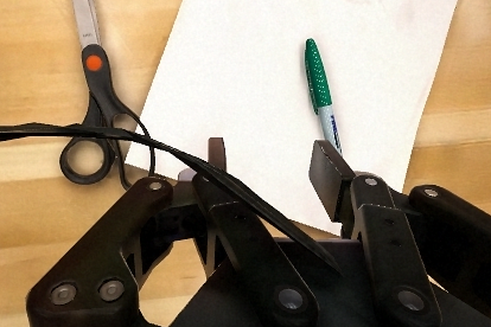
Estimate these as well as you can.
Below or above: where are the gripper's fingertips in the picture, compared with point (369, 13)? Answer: below
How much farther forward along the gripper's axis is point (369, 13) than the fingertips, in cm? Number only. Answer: 13.6
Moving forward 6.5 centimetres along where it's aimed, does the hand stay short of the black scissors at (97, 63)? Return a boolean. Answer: true
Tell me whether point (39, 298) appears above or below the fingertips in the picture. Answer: below
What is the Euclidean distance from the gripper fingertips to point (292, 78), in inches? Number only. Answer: 4.7
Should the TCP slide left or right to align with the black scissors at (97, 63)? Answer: left
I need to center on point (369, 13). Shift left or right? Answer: right
